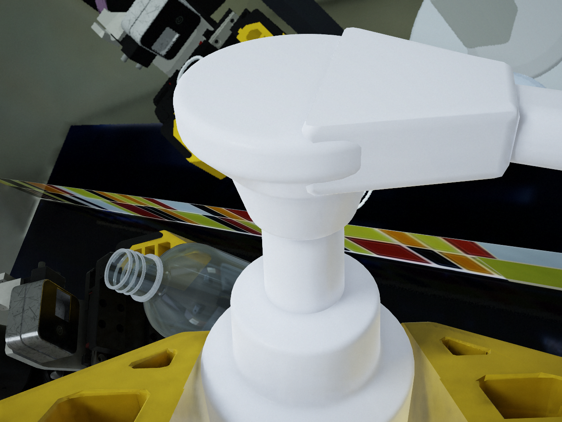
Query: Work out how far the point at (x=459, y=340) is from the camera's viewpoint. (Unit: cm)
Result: Around 8.4cm.
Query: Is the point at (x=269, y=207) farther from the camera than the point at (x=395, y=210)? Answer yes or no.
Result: no
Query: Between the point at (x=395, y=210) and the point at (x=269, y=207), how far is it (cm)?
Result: Roughly 23.2cm in a straight line.
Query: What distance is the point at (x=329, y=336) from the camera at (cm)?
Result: The camera is 6.9cm from the point at (x=329, y=336).
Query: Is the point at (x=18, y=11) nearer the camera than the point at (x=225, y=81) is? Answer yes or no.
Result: no
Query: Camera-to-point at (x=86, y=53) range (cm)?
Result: About 21.1cm.
